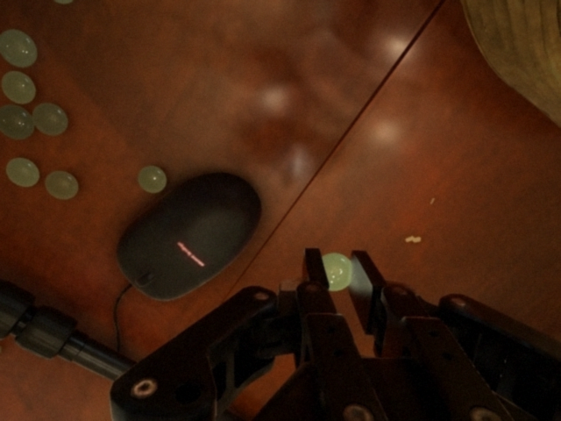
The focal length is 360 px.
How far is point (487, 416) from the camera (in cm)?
7.1
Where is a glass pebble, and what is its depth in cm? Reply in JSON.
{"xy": [30, 173], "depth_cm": 22.2}
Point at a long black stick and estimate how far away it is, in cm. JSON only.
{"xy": [18, 321], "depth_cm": 23.2}
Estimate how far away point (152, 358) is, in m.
0.09
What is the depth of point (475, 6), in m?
0.12
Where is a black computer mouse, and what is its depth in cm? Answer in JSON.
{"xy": [219, 210], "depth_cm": 21.8}
